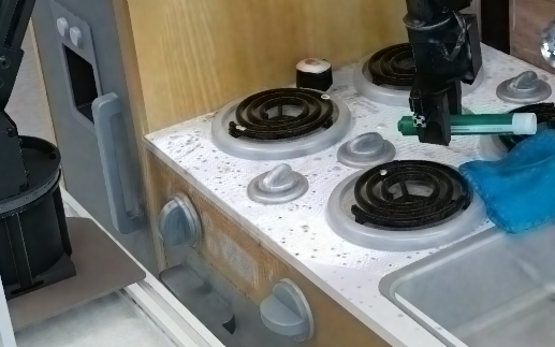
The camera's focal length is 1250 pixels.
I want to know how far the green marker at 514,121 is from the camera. Approx. 100.6 centimeters.
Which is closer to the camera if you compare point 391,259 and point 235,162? Point 391,259.
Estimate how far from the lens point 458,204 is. Approx. 101.6 centimeters.
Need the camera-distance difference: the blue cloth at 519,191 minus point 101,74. Approx. -25.8 centimeters.
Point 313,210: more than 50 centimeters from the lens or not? Yes.
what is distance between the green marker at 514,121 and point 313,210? Approx. 18.8 centimeters.
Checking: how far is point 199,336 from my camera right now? Approx. 81.6 centimeters.
